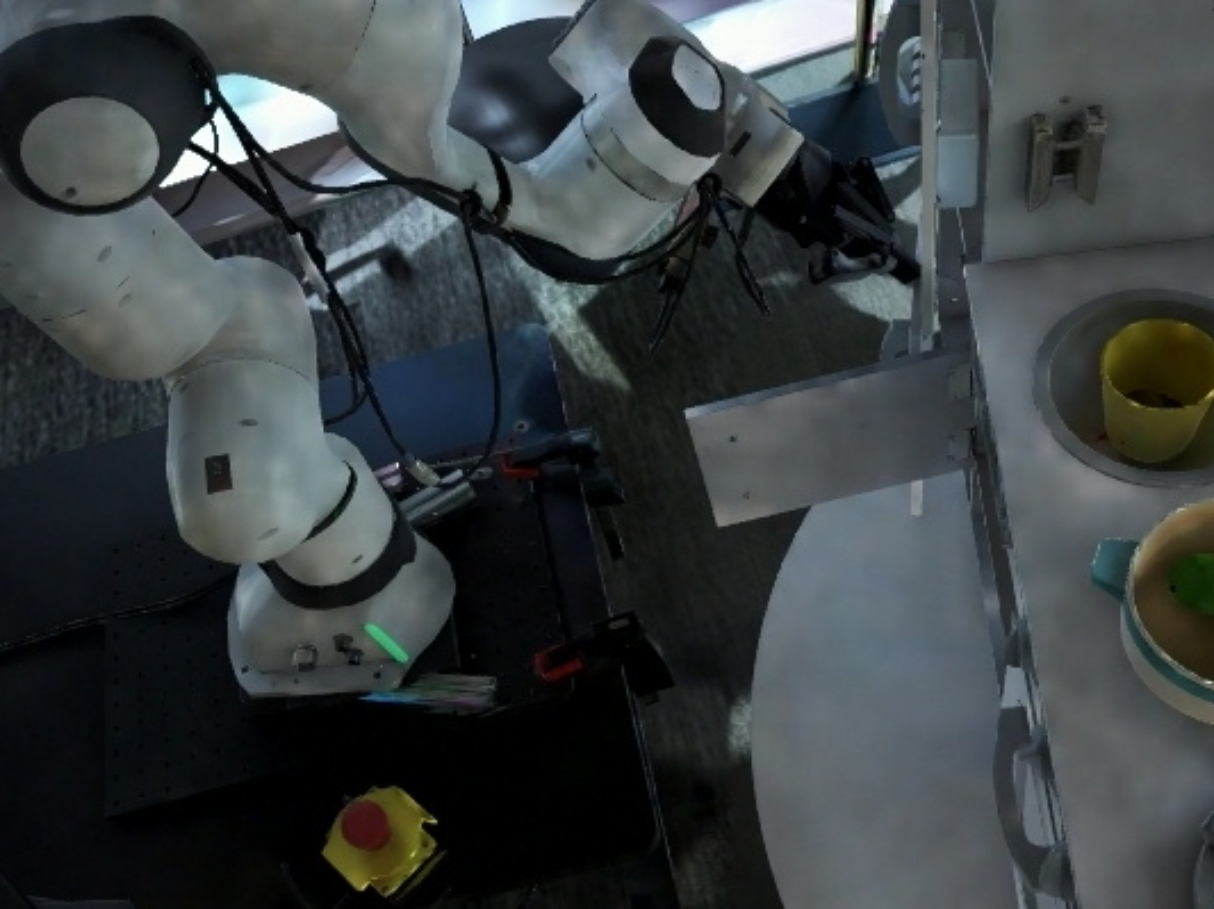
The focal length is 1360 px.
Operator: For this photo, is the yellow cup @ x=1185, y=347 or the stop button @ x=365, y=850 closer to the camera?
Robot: yellow cup
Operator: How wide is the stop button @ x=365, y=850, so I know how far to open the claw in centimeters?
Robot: 11.1
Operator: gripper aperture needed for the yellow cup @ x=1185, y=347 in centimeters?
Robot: 7.6
